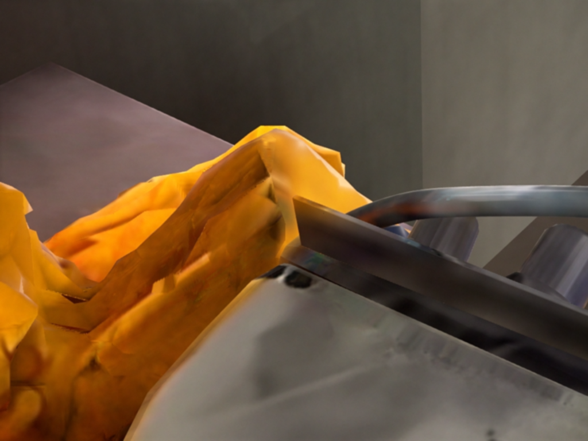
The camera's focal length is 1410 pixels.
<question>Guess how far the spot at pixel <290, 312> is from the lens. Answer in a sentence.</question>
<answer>It's roughly 0.334 m from the lens.</answer>
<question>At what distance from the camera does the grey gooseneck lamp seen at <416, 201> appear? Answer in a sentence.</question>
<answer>That's 0.325 m.</answer>
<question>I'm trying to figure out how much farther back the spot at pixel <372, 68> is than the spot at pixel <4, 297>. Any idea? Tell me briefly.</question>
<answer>Roughly 0.854 m.</answer>
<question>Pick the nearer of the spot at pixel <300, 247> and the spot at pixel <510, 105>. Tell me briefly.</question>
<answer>The spot at pixel <300, 247>, by the look of it.</answer>
